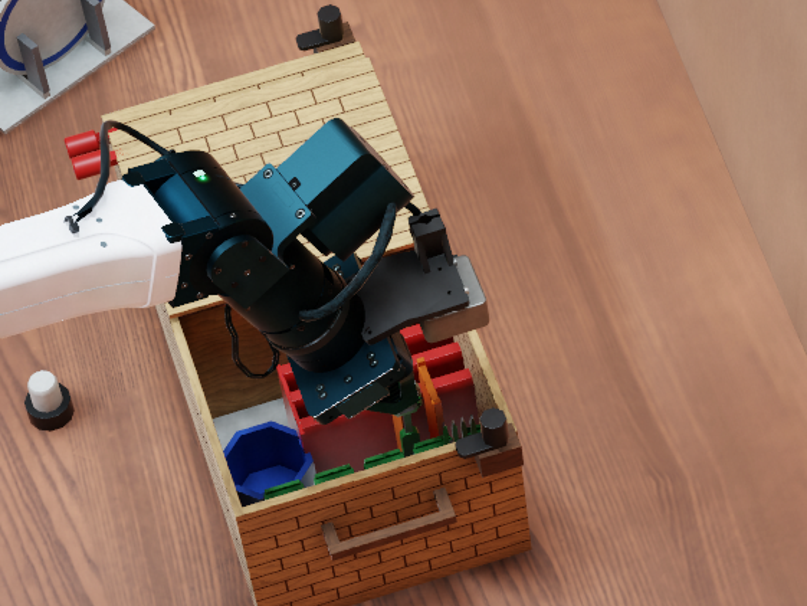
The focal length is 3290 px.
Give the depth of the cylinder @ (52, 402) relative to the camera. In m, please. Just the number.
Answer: 2.3
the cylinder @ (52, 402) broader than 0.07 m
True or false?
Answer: false
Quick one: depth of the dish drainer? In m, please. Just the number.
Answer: 2.5
